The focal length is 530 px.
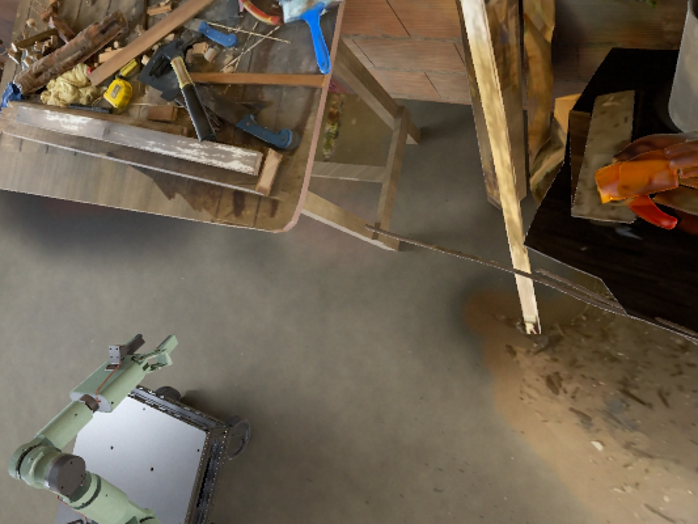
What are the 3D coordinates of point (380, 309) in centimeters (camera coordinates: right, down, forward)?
(10.7, 16.3, 182.1)

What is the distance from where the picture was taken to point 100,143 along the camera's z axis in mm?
1184

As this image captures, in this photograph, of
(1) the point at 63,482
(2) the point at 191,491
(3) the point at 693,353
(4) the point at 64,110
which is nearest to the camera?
(1) the point at 63,482

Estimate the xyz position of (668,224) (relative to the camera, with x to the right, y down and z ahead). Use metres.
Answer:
(0.579, -0.068, 0.978)

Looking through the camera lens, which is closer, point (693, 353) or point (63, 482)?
point (63, 482)

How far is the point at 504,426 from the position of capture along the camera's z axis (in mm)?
1604

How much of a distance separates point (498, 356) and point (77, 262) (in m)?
1.95

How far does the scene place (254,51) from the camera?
1.09 metres

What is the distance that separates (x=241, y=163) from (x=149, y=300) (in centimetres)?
147.7

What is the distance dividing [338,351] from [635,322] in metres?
0.92

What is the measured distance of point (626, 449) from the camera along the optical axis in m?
1.47

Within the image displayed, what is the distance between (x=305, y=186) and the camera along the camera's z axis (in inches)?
39.70

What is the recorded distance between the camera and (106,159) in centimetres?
123.7

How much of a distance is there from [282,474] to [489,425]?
2.494 feet

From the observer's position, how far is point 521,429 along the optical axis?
1.58 m

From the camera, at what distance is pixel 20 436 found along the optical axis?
98.38 inches

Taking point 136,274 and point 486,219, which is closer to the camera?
point 486,219
